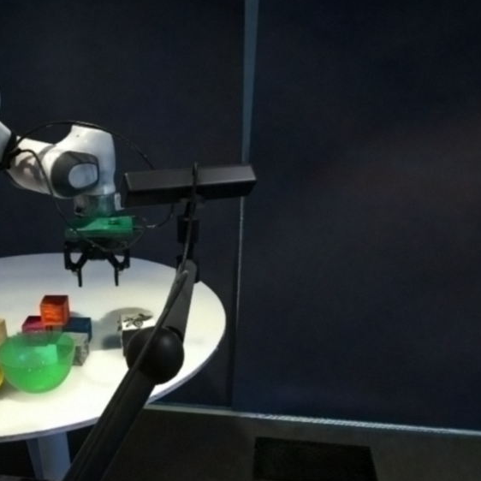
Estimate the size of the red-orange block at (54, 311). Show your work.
Physical size ≈ 7.3 cm
Opposite edges: (54, 295), (55, 325)
Size in pixels = √((55 − 54)² + (325 − 295)²) = 30 px
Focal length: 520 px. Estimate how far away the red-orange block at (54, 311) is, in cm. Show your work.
Depth = focal length × physical size ÷ size in pixels = 520 × 7.3 ÷ 30 = 126.5 cm
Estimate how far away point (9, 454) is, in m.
1.950
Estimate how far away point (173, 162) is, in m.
1.828
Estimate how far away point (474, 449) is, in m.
2.031
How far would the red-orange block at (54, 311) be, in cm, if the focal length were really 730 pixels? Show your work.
Depth = focal length × physical size ÷ size in pixels = 730 × 7.3 ÷ 30 = 177.6 cm
